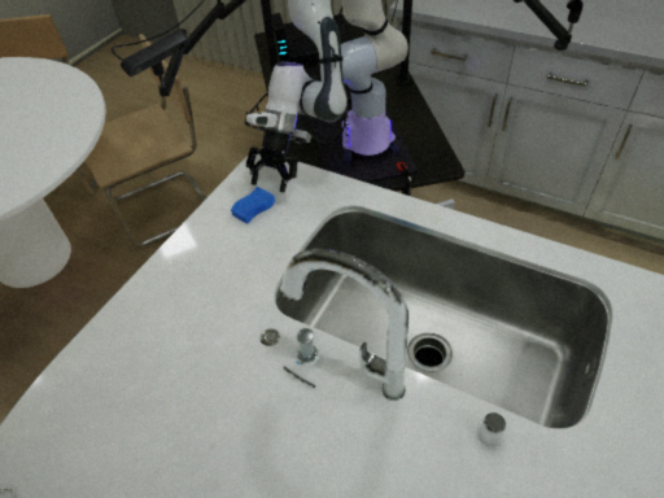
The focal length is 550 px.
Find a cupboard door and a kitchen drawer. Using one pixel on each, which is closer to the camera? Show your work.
Cupboard door: pixel (551, 140), depth ≈ 239.6 cm
Kitchen drawer: pixel (594, 74), depth ≈ 210.3 cm
Depths: 210.3 < 239.6
Closer to the camera: kitchen drawer
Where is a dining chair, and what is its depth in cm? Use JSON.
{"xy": [132, 138], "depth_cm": 257.4}
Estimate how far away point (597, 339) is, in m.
1.29
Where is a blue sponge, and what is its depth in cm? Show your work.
Pixel: (249, 205)
Edge pixels: (235, 217), (269, 192)
Apparent size = √((269 − 235)² + (217 − 192)²) = 42 px
Actual size ≈ 12.1 cm
Depth = focal length × actual size ÷ apparent size = 550 × 12.1 ÷ 42 = 158.5 cm
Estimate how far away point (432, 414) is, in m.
1.11
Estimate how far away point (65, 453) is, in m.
1.10
